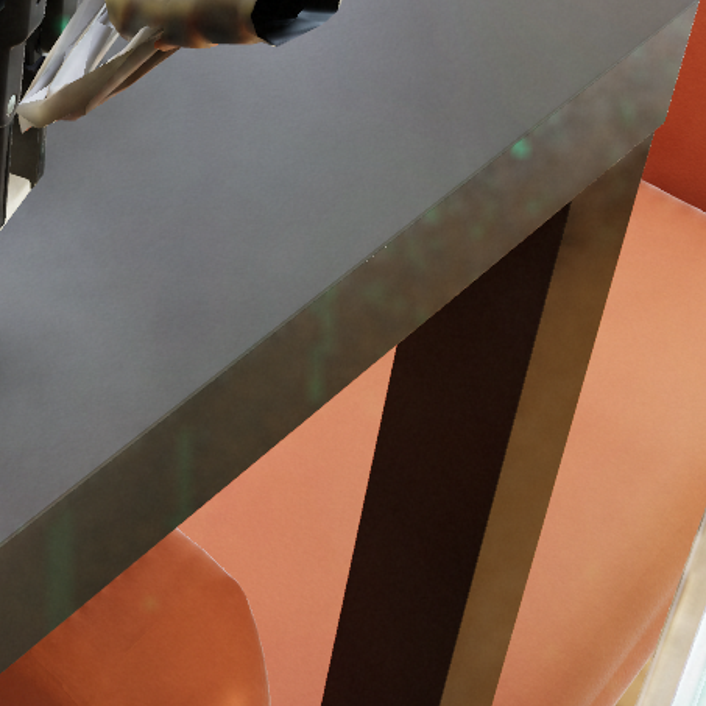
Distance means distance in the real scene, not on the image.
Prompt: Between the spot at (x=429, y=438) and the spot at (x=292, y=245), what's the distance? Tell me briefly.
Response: ~8.7 inches

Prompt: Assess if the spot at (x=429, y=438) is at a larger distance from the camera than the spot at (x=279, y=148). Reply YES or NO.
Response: YES

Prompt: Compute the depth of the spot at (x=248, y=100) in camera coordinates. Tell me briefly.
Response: Depth: 27.7 inches.

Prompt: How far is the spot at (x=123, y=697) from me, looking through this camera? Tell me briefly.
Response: 32.6 inches from the camera.

